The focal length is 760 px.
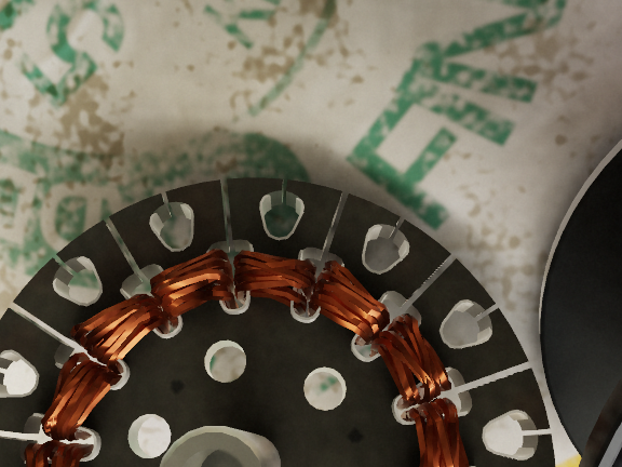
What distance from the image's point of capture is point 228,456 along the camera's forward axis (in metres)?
0.099

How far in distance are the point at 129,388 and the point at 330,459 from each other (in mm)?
44

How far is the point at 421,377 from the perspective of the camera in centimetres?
15.4

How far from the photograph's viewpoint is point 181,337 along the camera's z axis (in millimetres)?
162

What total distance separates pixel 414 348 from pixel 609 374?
4.7 cm

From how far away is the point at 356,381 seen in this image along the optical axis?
0.527 ft

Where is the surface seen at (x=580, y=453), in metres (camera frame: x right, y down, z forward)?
(0.062, 0.051, 0.180)

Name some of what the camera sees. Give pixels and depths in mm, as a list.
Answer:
- dark wound stator (278, 403): 159 mm

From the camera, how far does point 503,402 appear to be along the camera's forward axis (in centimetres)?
16.0

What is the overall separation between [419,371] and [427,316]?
1.5cm

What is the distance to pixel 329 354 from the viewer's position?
16.2 centimetres

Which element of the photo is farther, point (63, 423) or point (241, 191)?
point (241, 191)

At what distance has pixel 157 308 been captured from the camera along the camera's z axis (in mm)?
165

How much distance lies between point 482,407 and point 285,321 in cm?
4.4

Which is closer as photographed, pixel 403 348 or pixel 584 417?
pixel 403 348

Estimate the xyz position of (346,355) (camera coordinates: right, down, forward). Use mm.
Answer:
(7, 26, 162)

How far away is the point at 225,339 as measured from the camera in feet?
0.532
